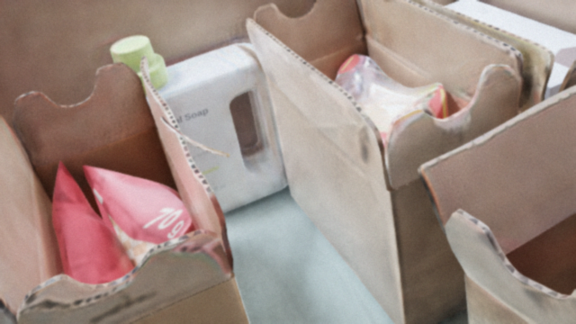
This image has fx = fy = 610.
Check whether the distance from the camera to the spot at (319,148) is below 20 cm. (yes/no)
no
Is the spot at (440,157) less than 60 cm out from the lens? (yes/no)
yes
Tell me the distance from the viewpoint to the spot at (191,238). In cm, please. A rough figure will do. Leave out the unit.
29
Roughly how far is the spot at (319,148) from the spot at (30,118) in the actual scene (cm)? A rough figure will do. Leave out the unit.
22
